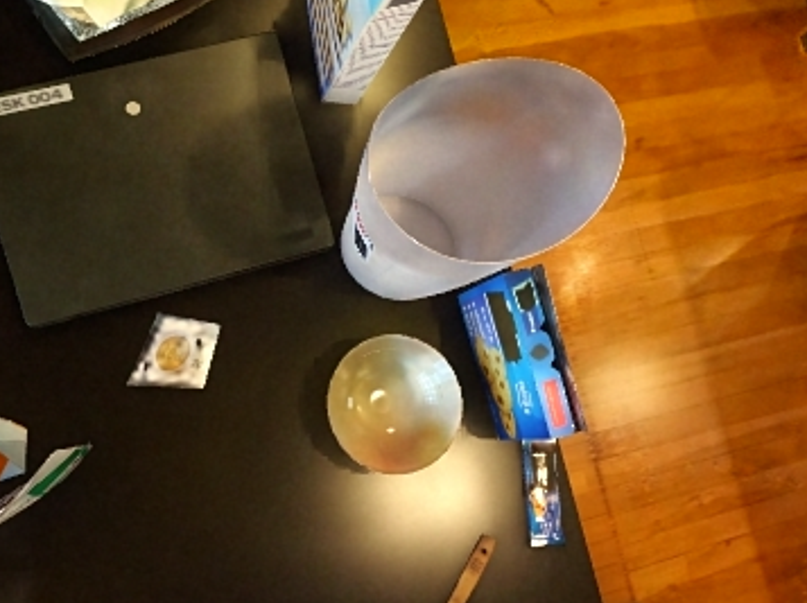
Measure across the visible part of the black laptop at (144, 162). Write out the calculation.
Real size ≈ 29.0 cm
Edges: (118, 65), (179, 290)
Size in pixels = √((179 - 118)² + (290 - 65)²) = 233 px
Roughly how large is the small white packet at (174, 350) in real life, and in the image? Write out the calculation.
Real size ≈ 8.4 cm
Edges: (165, 385), (183, 318)
Size in pixels = √((183 - 165)² + (385 - 318)²) = 69 px
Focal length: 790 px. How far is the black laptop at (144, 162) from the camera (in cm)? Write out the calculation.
Depth = focal length · real size / size in pixels = 790 · 29.0 / 233 = 98.3 cm
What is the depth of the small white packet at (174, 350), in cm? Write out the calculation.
Depth = focal length · real size / size in pixels = 790 · 8.4 / 69 = 96.2 cm
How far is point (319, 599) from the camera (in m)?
0.94
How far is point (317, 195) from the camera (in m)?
0.99
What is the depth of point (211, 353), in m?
0.96
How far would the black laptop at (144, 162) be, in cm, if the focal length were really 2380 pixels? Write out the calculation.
Depth = focal length · real size / size in pixels = 2380 · 29.0 / 233 = 296.2 cm
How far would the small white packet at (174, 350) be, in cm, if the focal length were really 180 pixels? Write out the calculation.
Depth = focal length · real size / size in pixels = 180 · 8.4 / 69 = 21.9 cm
